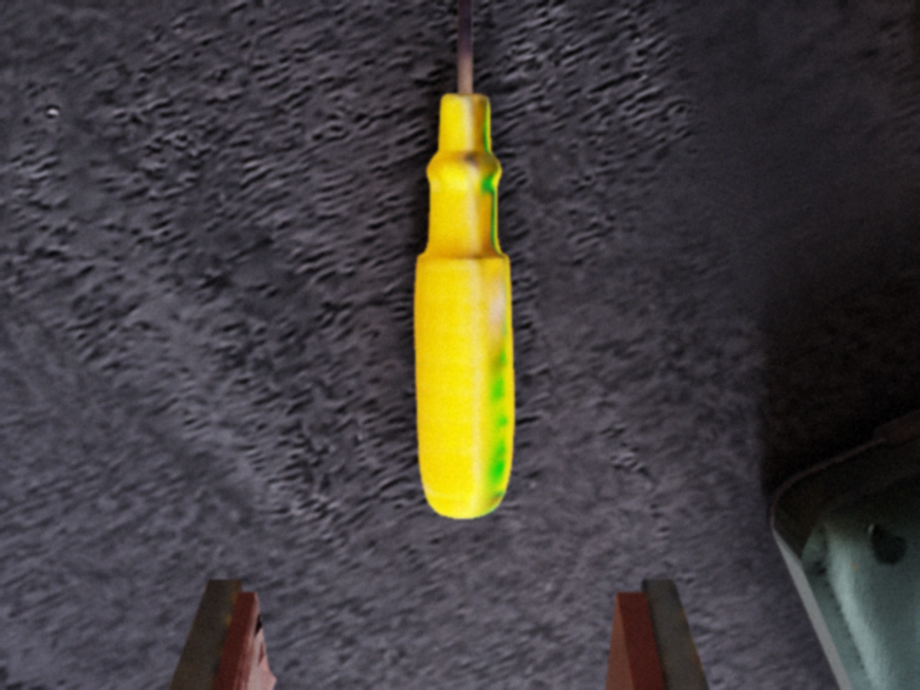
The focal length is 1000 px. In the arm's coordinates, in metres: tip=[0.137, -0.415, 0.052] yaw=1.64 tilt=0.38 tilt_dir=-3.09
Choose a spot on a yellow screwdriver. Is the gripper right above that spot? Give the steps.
Yellow screwdriver: at (443, 328)
Going straight down, the gripper lands at: (444, 503)
Offset right in the image ≈ 0.000 m
Offset up in the image ≈ 0.029 m
Image right, in the arm's axes = (cos(yaw), sin(yaw)) = (cos(1.64), sin(1.64)) = (-0.069, 0.998)
Image up, in the arm's axes = (-sin(yaw), cos(yaw)) = (-0.998, -0.069)
Move = offset right × image right + offset up × image up = 0.000 × (-0.069, 0.998) + 0.029 × (-0.998, -0.069) = (-0.029, -0.002) m
New position = tip + move = (0.137, -0.415) + (-0.029, -0.002) = (0.108, -0.417) m
Length of the move = √((-0.029)² + (-0.002)²) = 0.029 m
Lined up (within 0.02 m)? 0.029 ≥ 0.02, so no
